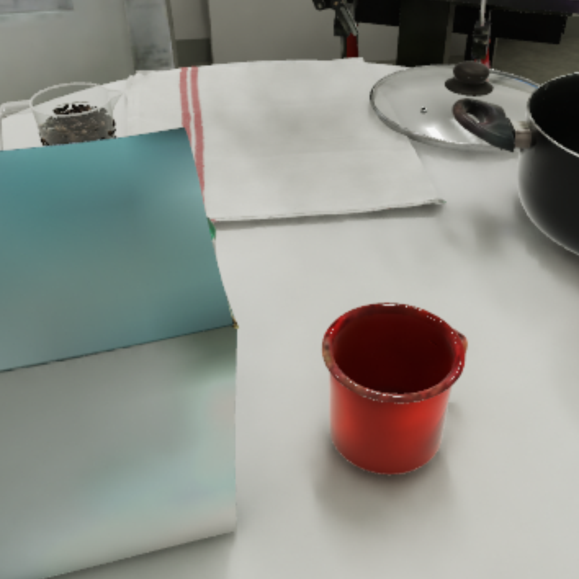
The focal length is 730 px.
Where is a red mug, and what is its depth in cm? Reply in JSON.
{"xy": [396, 411], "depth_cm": 44.1}
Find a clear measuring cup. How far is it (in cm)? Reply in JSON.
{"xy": [85, 94], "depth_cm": 79.1}
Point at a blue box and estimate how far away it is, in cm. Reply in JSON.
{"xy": [15, 404], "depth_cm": 34.1}
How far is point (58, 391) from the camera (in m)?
0.34
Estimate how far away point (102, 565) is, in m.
0.43
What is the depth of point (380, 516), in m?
0.46
